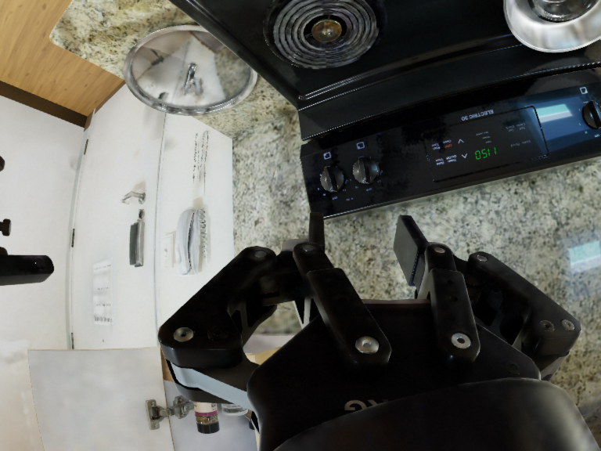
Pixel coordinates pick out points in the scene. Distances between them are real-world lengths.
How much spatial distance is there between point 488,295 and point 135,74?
75.1 cm

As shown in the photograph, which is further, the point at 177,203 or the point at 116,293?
the point at 116,293

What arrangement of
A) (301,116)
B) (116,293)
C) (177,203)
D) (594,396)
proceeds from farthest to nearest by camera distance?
1. (116,293)
2. (177,203)
3. (301,116)
4. (594,396)

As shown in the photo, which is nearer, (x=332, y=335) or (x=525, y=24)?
(x=332, y=335)

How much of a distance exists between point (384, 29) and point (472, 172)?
30.9cm

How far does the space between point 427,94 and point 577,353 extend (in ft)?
1.962

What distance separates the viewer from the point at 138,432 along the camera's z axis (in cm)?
42.9

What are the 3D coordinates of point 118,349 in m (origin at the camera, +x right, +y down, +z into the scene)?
(-0.321, 0.219, 0.458)

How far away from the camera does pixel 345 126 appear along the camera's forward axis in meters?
0.653

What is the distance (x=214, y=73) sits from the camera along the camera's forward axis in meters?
0.624

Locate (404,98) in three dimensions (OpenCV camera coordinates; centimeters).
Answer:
(21.5, -26.4, 58.8)

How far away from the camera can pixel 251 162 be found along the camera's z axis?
0.873 meters

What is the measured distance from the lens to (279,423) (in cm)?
5.7

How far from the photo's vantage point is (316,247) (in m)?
0.123

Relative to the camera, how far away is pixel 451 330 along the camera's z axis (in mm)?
73

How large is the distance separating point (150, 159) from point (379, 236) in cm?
101.3

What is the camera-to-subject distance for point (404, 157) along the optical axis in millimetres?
557

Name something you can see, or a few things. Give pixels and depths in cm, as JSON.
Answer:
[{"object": "stove knob", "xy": [361, 172], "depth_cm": 56.7}, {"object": "burner", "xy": [322, 34], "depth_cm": 48.5}]
